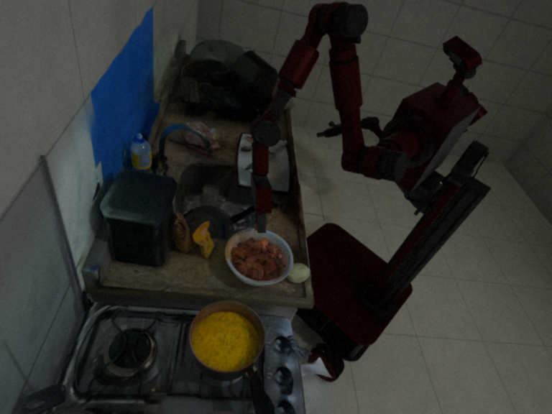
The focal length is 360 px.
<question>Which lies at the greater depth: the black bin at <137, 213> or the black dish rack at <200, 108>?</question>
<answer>the black dish rack</answer>
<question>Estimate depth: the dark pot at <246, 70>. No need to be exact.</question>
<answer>5 ft</answer>
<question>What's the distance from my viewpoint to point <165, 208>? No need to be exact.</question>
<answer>3 ft</answer>
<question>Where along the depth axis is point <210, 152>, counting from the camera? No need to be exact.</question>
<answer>4 ft</answer>
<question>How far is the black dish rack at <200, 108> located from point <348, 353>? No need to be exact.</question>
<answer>4 ft</answer>
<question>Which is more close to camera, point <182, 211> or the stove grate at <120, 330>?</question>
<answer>the stove grate at <120, 330></answer>
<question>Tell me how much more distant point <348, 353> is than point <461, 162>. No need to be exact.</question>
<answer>2 ft</answer>
